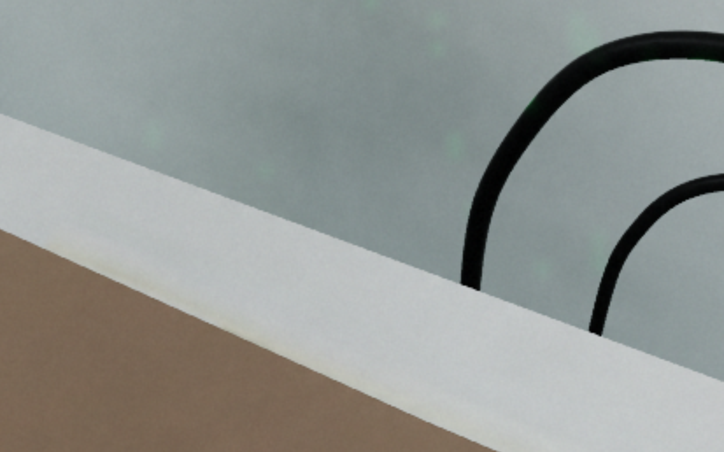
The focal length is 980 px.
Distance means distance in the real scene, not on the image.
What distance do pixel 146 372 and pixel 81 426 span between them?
0.037 feet

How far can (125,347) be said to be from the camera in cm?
15.9

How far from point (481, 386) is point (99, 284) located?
0.064 m

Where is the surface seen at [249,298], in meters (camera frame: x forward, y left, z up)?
(0.166, 0.017, -0.011)

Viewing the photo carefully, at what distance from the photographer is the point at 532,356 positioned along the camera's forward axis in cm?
15.3

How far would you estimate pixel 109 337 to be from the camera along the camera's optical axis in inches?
6.33

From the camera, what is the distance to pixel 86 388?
15.4 centimetres

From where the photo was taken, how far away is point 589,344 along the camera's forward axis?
0.505 ft

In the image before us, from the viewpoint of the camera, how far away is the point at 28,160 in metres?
0.195

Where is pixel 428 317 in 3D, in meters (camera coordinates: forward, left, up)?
(0.160, -0.011, -0.015)

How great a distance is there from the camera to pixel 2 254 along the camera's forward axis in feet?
0.575

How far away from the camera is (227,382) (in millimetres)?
153

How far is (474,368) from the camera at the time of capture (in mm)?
153

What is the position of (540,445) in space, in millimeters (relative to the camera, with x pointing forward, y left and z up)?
(142, -26, -31)
